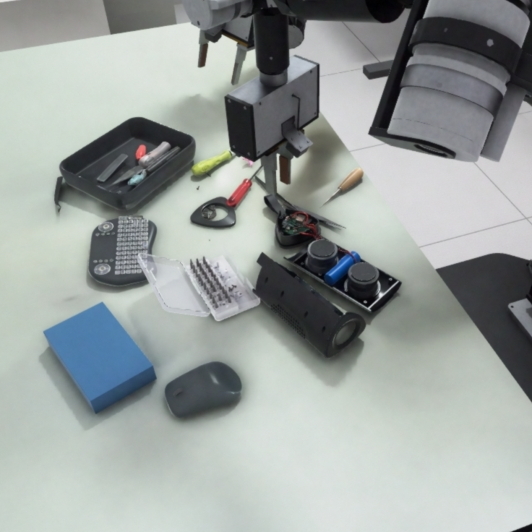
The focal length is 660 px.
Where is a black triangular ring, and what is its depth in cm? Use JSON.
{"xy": [195, 216], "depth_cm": 105.5}
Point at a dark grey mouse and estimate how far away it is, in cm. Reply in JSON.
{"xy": [196, 396], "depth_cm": 79.3}
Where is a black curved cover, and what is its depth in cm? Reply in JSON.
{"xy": [288, 296], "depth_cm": 87.1}
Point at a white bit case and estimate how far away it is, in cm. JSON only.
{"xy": [194, 277], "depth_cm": 94.8}
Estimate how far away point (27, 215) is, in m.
1.06
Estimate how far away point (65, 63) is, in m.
1.42
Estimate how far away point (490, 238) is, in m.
2.17
